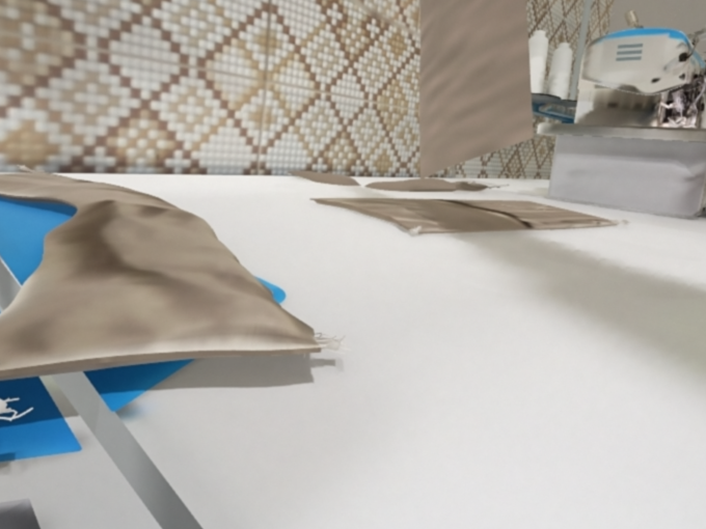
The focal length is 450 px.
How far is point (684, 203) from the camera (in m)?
0.534
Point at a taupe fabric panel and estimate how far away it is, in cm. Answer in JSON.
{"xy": [523, 219], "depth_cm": 35.5}
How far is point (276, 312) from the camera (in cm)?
11.2
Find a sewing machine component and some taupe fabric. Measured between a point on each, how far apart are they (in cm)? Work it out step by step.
Sewing machine component: at (669, 156), depth ≈ 53.7 cm
Taupe fabric: at (427, 185), depth ≈ 57.3 cm
Difference across the image ≈ 28.3 cm
Depth difference = 57.3 − 53.7 = 3.6 cm
Straight-line distance = √(difference across the image² + depth difference²) = √(28.3² + 3.6²) = 28.5 cm
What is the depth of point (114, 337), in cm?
9.5
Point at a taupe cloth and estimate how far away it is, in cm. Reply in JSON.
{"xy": [133, 283], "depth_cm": 12.5}
